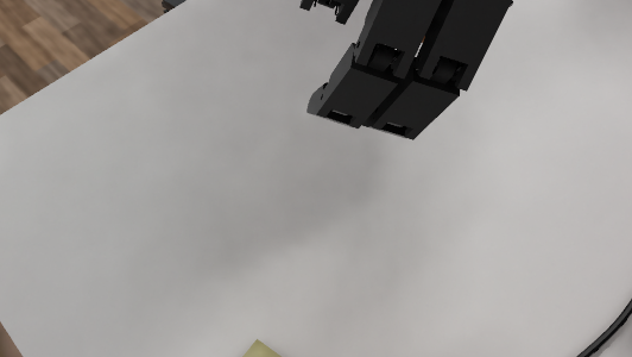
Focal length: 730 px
whats closer to the camera the spot at pixel (x=625, y=319) or the spot at pixel (x=475, y=5)

the spot at pixel (x=475, y=5)

Report the depth value at the spot at pixel (x=383, y=37). In cm, please.

approximately 34.2 cm

camera to the spot at pixel (x=364, y=33) distance pls
In cm, please.

approximately 34.9 cm

Estimate how far from the lens the spot at pixel (x=418, y=107) is. In cm, please.

approximately 38.0 cm

What distance separates the spot at pixel (x=454, y=10) from the camera? In cm, please.

approximately 33.8 cm

